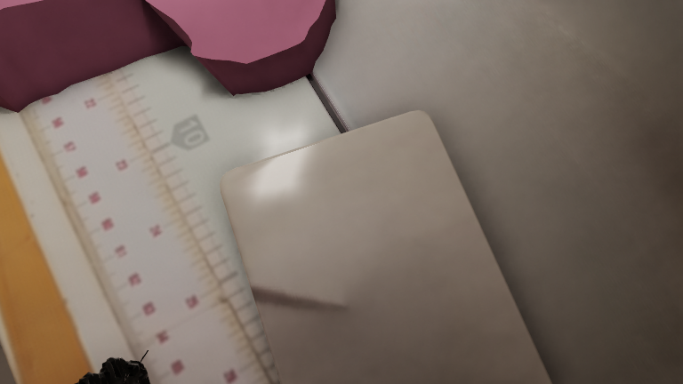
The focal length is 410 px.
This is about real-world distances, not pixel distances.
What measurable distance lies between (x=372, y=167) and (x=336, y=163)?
11mm

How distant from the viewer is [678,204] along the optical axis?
146 millimetres

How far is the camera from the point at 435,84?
0.152m

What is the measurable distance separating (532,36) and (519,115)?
0.035m

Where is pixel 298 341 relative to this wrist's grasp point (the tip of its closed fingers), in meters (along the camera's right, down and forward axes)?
(-0.012, -0.006, 0.020)

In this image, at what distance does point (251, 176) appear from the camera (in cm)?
12.4

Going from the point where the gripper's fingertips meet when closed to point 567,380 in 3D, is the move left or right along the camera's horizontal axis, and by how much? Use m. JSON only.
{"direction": "right", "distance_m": 0.070}

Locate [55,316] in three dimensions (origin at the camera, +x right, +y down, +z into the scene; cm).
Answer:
(-8.5, 3.7, 12.3)

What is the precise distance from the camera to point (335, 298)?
4.57 inches

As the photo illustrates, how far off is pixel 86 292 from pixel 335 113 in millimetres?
99

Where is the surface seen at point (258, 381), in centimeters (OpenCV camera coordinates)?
(-2.5, 5.6, 12.2)

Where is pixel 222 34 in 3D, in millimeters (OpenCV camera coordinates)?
(-37, -50, 129)

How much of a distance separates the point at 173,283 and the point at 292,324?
42mm

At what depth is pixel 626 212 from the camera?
144 mm

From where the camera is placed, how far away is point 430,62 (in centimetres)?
15.4

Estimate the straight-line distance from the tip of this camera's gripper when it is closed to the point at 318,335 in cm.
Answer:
2.3

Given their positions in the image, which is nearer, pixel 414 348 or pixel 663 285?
pixel 414 348

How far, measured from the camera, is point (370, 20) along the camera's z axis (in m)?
0.157

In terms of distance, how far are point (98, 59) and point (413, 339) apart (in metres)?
0.135

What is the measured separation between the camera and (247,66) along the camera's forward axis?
0.133 m

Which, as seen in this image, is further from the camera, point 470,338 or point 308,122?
point 308,122

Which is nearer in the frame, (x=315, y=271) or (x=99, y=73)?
(x=315, y=271)

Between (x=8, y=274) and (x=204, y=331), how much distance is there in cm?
6.2

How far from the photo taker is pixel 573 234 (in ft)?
0.461
